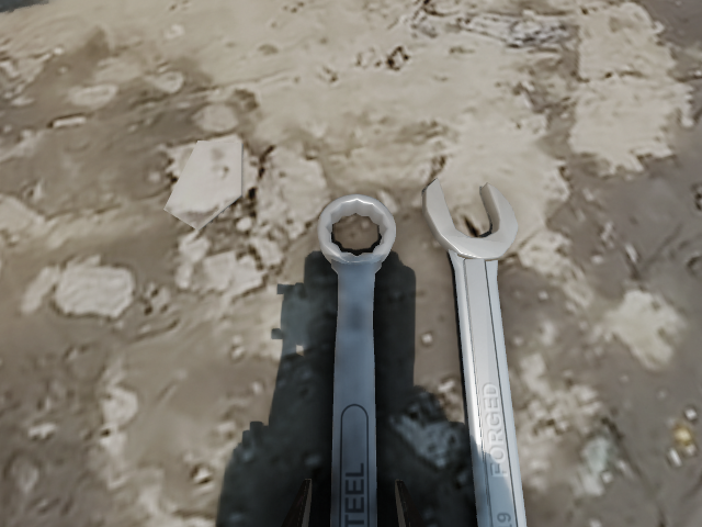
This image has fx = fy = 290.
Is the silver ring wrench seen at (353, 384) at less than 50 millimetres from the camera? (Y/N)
N

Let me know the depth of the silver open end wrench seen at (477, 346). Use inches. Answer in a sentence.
From the lens, the silver open end wrench seen at (477, 346) is about 4.3 inches away.

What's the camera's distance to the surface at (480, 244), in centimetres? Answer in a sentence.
From the lens, the surface at (480, 244) is about 11.9 centimetres away.

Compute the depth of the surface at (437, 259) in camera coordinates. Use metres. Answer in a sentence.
The depth of the surface at (437, 259) is 0.125 metres.

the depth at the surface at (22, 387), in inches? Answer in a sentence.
The z-distance from the camera to the surface at (22, 387) is 4.5 inches.

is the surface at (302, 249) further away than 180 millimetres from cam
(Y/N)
N

